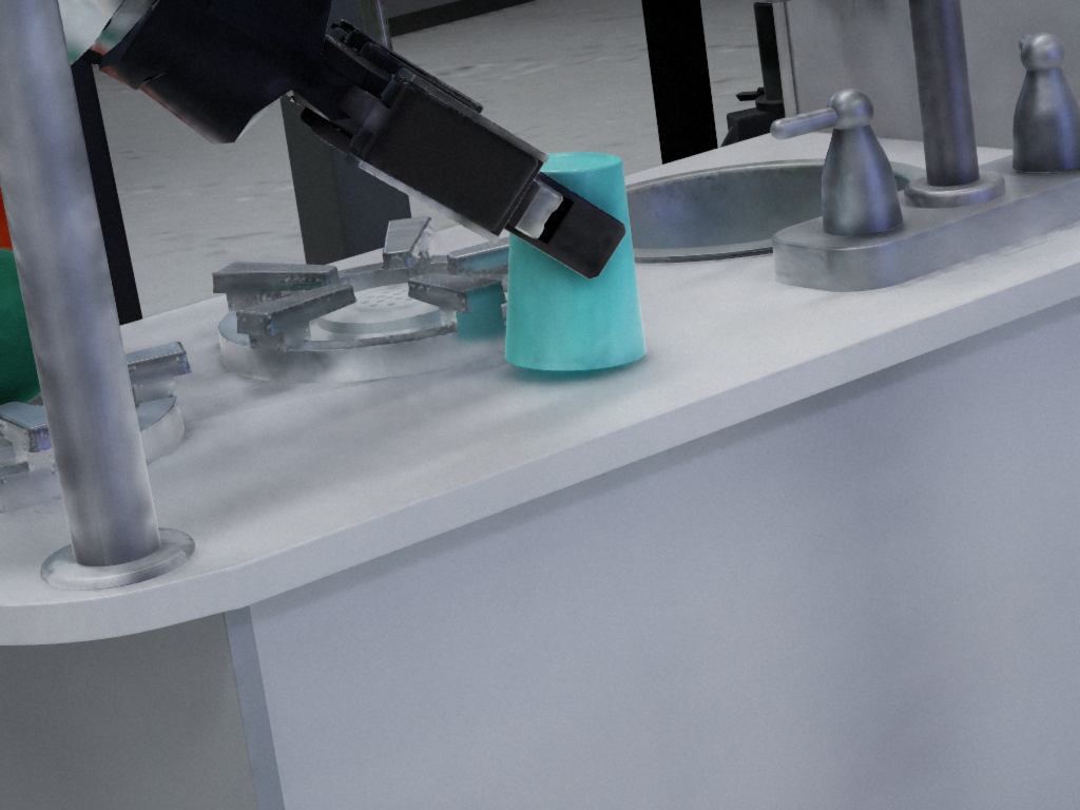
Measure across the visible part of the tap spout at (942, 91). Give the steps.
Real size ≈ 1.9 cm
Edge pixels: (918, 94), (970, 89)
Size in the image = √((970 − 918)² + (94 − 89)²) = 52 px
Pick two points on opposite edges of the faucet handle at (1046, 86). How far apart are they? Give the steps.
Real size ≈ 5.3 cm
Edge pixels: (1046, 32), (1046, 172)
Size in the image = 172 − 32 = 140 px
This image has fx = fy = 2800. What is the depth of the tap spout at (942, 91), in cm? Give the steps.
Depth = focal length × real size ÷ size in the image = 2800 × 1.9 ÷ 52 = 102.3 cm
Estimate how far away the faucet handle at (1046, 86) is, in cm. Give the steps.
Depth = focal length × real size ÷ size in the image = 2800 × 5.3 ÷ 140 = 106.0 cm
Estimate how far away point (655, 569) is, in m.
0.908
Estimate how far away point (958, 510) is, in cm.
99.2
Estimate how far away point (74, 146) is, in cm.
77.6
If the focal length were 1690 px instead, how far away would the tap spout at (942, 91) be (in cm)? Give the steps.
Depth = focal length × real size ÷ size in the image = 1690 × 1.9 ÷ 52 = 61.8 cm
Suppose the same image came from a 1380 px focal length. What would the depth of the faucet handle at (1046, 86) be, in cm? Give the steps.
Depth = focal length × real size ÷ size in the image = 1380 × 5.3 ÷ 140 = 52.2 cm
